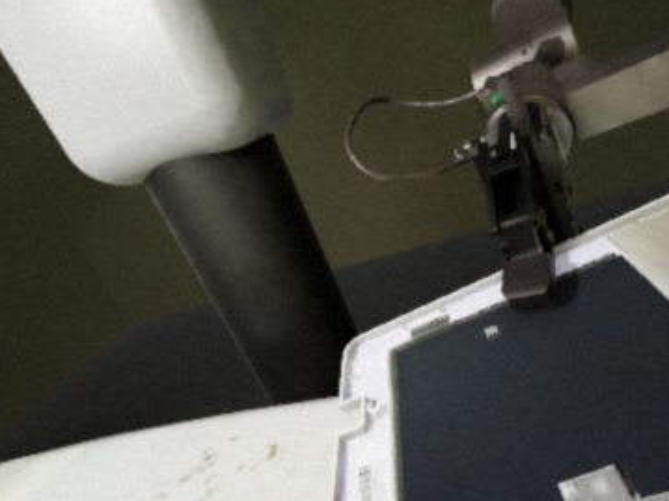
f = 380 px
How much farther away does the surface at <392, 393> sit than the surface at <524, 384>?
3.2 centimeters
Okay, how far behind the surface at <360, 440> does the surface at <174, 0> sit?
13.8 centimeters
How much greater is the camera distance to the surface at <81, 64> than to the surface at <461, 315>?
15.0 centimeters
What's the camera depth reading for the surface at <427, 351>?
15.0 centimeters
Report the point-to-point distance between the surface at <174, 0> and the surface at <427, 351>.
28.6 centimeters
